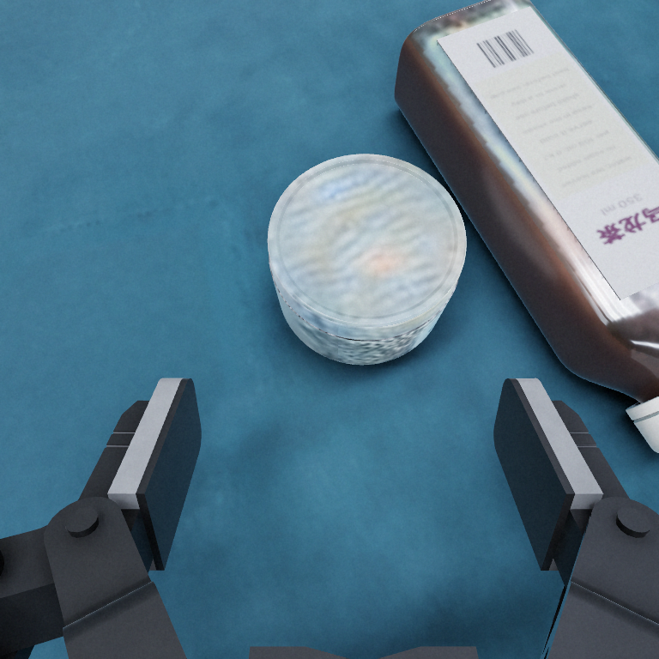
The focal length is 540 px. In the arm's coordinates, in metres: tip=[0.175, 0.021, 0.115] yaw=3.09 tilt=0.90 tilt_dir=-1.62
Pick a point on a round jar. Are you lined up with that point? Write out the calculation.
Round jar: at (320, 342)
Spot straight below the gripper: (343, 432)
Error right in the image ≈ -0.008 m
Error up in the image ≈ 0.027 m
Image right, in the arm's axes = (cos(yaw), sin(yaw)) = (cos(3.09), sin(3.09)) = (-0.999, 0.052)
Image up, in the arm's axes = (-sin(yaw), cos(yaw)) = (-0.052, -0.999)
Move = error right * image right + error up * image up = -0.008 * (-0.999, 0.052) + 0.027 * (-0.052, -0.999) = (0.007, -0.027) m
Target = tip + move = (0.175, 0.021) + (0.007, -0.027) = (0.182, -0.006) m
Length of the move = sqrt(0.007^2 + (-0.027)^2) = 0.028 m
Lined up (within 0.02 m)? 0.028 >= 0.02, so no
